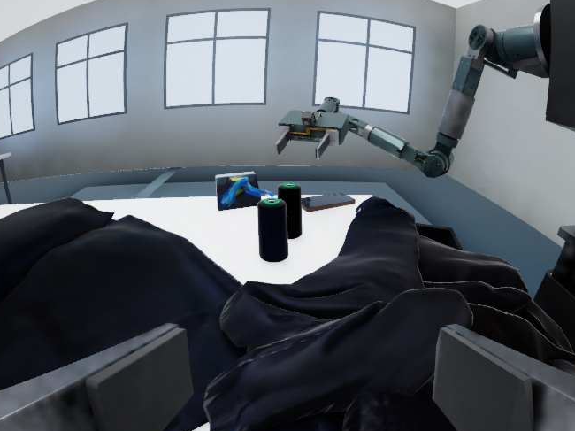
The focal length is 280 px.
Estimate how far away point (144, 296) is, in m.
0.347
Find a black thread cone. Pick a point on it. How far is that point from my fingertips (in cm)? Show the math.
Where the fingertips would meet: at (311, 372), depth ≈ 7.2 cm
Black thread cone: at (267, 239), depth ≈ 48.0 cm
Forward = object depth - fingertip depth = 48.0 - 7.2 = 40.8 cm
Right of the fingertips ≈ -8.0 cm
Down from the fingertips ≈ -0.5 cm
Straight-line distance = √(forward² + right² + down²) = √(40.8² + (-8.0)² + (-0.5)²) = 41.6 cm
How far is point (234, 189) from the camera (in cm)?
69.7
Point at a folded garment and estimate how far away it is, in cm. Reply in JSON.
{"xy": [72, 219], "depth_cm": 47.3}
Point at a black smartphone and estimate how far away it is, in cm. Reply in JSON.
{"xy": [323, 200], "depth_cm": 77.7}
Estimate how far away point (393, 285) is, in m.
0.334
